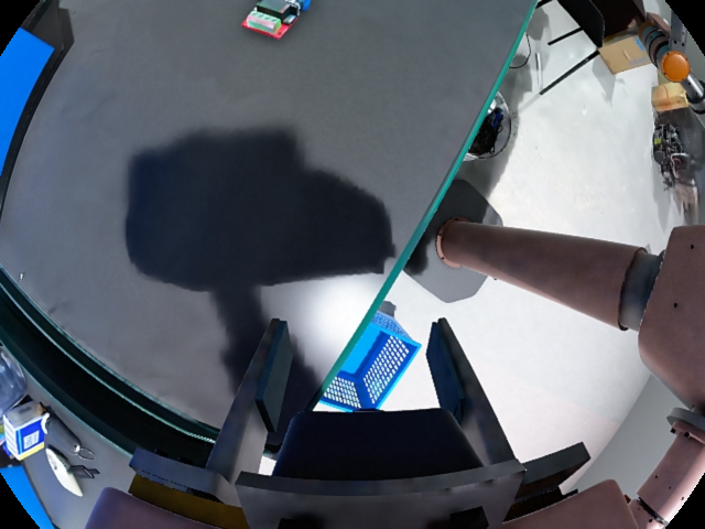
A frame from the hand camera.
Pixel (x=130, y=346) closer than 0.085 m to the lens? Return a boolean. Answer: false
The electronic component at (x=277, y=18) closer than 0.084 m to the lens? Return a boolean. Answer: false
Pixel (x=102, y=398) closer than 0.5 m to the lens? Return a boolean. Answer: true
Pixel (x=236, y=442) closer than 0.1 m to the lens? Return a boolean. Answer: true
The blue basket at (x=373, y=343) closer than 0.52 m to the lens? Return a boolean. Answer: false
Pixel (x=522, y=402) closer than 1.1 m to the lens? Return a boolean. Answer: false
